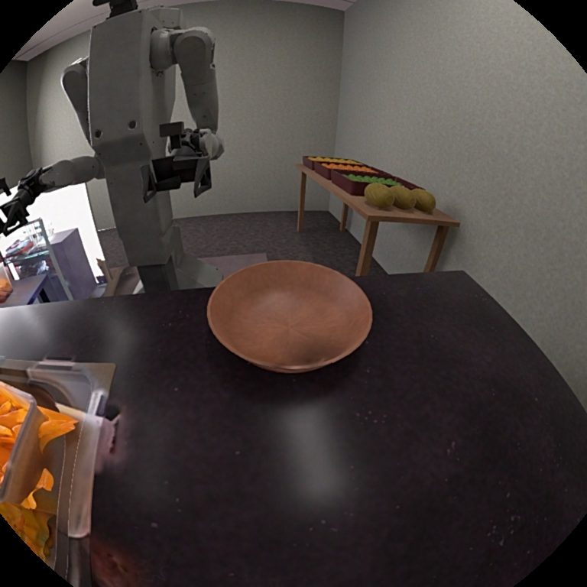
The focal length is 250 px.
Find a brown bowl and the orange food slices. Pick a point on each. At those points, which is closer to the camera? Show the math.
Brown bowl: at (327, 303), depth ≈ 33.2 cm
Orange food slices: at (61, 425), depth ≈ 15.2 cm
Comparison: 15.2 < 33.2
Answer: orange food slices
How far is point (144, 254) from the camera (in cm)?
80.0
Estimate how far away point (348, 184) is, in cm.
134.1
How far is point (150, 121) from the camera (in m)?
0.546
